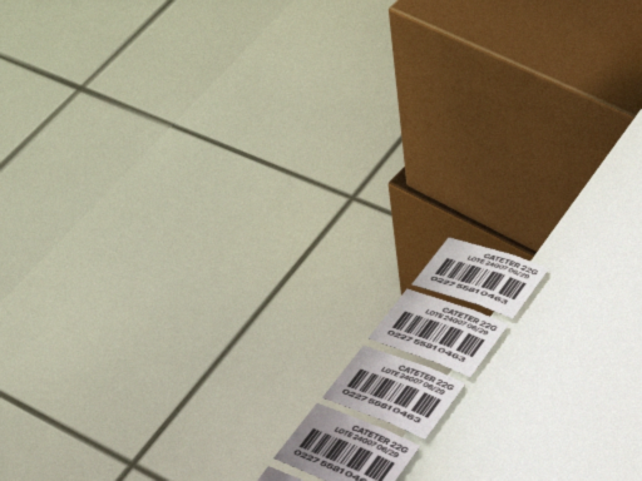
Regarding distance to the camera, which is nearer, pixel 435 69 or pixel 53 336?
pixel 435 69

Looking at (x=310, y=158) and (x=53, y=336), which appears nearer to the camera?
(x=53, y=336)

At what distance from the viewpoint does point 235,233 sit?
6.348ft

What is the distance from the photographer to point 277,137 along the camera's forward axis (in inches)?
80.46

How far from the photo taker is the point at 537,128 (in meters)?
1.388

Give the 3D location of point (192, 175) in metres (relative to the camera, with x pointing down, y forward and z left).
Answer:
(-0.087, 2.013, 0.172)

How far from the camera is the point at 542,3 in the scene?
140.0 centimetres

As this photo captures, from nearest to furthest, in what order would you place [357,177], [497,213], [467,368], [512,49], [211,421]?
[467,368] → [512,49] → [497,213] → [211,421] → [357,177]

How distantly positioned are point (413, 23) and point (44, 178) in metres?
0.793

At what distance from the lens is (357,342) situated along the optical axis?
5.889 ft

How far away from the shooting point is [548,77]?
4.375 feet

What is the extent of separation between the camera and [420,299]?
1.382 ft

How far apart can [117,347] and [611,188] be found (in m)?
1.440

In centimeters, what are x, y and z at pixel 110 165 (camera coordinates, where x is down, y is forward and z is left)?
(-10.2, 204.4, 28.6)

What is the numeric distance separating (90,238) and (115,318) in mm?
145

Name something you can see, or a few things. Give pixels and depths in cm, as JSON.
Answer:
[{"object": "barcode label", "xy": [405, 400], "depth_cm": 39.6}]

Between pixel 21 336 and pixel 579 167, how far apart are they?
2.615 feet

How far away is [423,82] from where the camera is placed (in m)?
1.460
